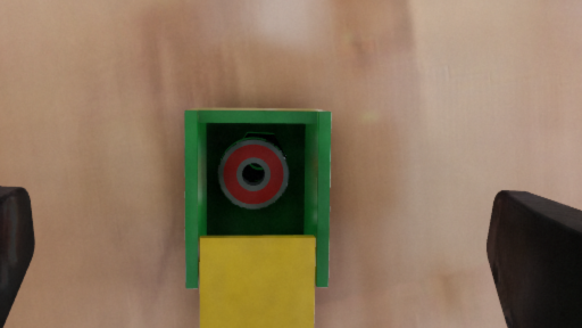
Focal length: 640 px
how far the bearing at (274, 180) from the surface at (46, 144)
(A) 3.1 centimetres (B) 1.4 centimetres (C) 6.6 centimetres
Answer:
(C)
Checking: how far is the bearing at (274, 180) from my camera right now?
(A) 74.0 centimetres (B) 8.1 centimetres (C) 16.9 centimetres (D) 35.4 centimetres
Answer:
(C)
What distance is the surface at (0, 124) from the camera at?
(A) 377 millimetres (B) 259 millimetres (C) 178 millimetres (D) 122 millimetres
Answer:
(C)
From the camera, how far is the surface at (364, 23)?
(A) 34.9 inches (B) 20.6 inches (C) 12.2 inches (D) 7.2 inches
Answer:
(D)
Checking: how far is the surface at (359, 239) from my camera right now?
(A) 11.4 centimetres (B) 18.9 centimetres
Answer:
(B)
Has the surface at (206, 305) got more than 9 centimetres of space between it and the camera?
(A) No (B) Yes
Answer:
(B)
